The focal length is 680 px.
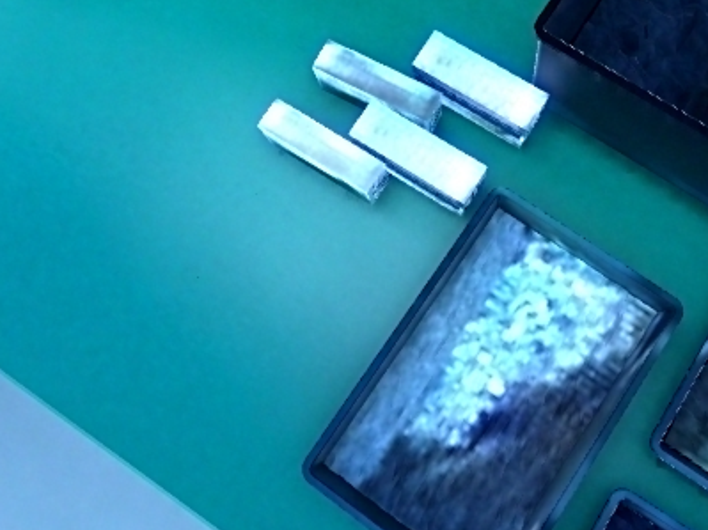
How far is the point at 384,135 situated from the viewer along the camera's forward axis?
465 mm

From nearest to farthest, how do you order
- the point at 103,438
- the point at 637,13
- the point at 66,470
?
1. the point at 637,13
2. the point at 103,438
3. the point at 66,470

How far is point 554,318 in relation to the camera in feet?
1.495

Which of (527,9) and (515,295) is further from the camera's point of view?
(527,9)

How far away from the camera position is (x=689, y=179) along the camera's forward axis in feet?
1.465

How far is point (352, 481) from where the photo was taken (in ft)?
1.512

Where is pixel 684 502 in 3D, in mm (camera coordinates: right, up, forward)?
(221, -159, 451)

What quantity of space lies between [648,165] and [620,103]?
3.37 inches

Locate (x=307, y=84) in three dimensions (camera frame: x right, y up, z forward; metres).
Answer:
(-0.035, 0.141, 0.520)

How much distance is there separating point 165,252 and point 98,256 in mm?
51

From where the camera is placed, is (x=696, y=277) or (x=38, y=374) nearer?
(x=696, y=277)

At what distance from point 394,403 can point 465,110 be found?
216 millimetres

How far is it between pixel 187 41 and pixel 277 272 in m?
0.200

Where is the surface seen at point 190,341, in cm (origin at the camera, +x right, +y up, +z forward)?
(-11.6, -5.4, 50.4)

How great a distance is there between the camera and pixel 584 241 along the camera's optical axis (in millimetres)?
439

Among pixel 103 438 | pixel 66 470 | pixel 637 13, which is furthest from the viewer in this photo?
pixel 66 470

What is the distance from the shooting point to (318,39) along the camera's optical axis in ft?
1.720

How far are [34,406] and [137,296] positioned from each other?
2.896ft

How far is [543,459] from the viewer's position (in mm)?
446

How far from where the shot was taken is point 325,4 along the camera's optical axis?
52.8 centimetres

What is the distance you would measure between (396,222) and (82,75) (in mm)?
276

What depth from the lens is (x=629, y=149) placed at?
18.31 inches

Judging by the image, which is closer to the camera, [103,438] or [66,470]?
[103,438]
